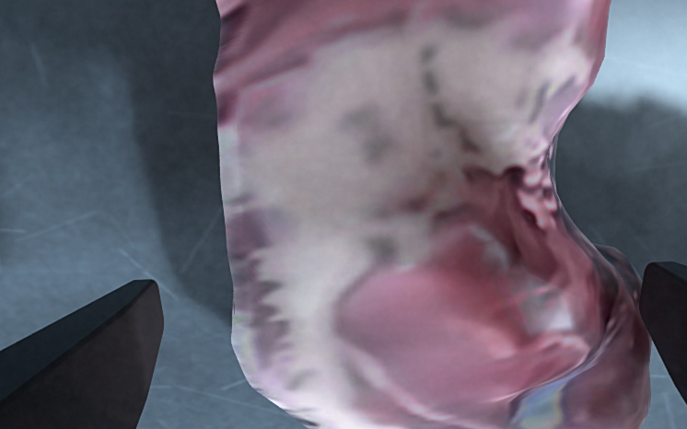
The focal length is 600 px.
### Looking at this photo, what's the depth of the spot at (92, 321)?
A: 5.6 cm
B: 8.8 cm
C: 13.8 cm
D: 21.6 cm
B

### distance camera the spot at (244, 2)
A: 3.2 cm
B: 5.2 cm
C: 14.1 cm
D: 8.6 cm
C

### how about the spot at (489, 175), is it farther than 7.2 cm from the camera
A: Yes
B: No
A

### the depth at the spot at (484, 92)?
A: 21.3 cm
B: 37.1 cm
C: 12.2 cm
C

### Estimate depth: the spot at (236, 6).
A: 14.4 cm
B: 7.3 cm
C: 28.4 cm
A

